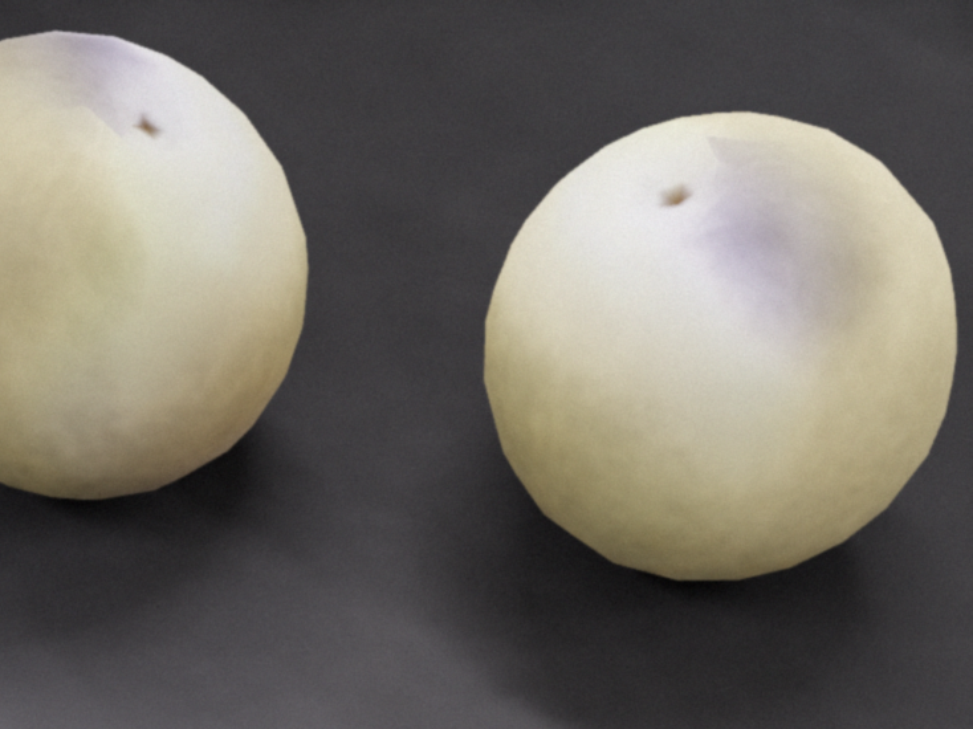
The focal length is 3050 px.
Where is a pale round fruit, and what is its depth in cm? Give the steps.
Pixel: (77, 239)
Opposite edges: (41, 33), (136, 492)
Apparent span = sqrt((136 - 41)^2 + (492 - 33)^2) = 469 px
Real span ≈ 8.4 cm
Depth = focal length * real span / apparent span = 3050 * 8.4 / 469 = 54.6 cm
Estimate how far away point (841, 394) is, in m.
0.52
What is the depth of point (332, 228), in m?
0.64
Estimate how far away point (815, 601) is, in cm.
57.1
